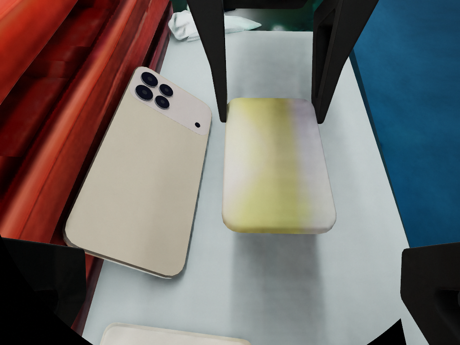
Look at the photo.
the beige phone at <156, 134> distance from fingertips - 17.8 cm
the surface at <138, 162> offset left or right of the jaws - Left by 6.8 cm
approach-axis distance from the jaw tips to the surface at <232, 181> - 7.1 cm
fingertip-to-surface at <196, 315> displacement - Left by 2.4 cm; down by 6.8 cm; forward by 10.3 cm
the surface at <138, 162> z-depth - 22.7 cm
the surface at <138, 162> vert. offset from the tool axis, wrist cam - Up by 2.5 cm
